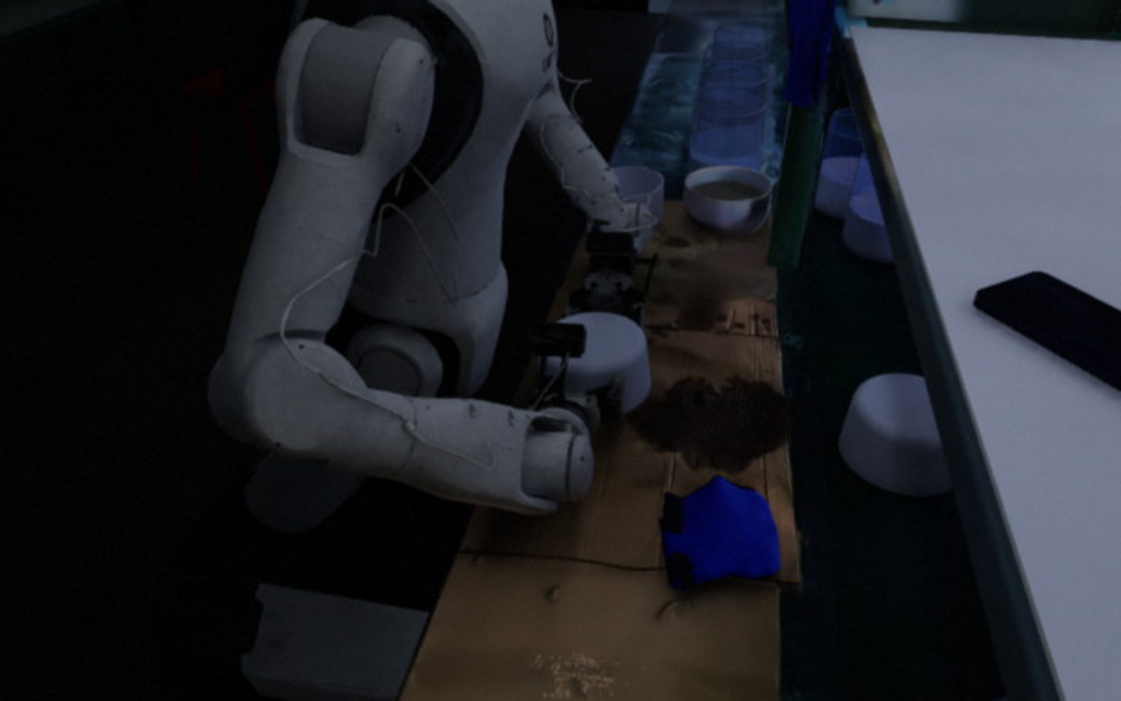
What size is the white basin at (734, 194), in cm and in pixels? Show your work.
True span ≈ 16.4 cm
Opposite edges: (683, 201), (770, 201)
Apparent span = 770 − 683 = 87 px
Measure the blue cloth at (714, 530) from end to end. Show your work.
True span ≈ 13.9 cm
Opposite edges: (661, 539), (773, 521)
Apparent span = √((773 − 661)² + (539 − 521)²) = 113 px
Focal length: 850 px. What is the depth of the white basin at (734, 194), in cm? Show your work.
Distance from the camera = focal length × true span ÷ apparent span = 850 × 16.4 ÷ 87 = 160.2 cm
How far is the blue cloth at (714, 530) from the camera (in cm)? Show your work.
Distance from the camera = focal length × true span ÷ apparent span = 850 × 13.9 ÷ 113 = 104.6 cm
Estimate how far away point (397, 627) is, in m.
1.341
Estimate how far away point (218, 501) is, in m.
1.657
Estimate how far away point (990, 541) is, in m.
0.440
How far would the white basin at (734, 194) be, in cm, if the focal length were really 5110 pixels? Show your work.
Distance from the camera = focal length × true span ÷ apparent span = 5110 × 16.4 ÷ 87 = 963.3 cm
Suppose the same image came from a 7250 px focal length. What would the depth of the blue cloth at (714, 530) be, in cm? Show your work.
Distance from the camera = focal length × true span ÷ apparent span = 7250 × 13.9 ÷ 113 = 891.8 cm
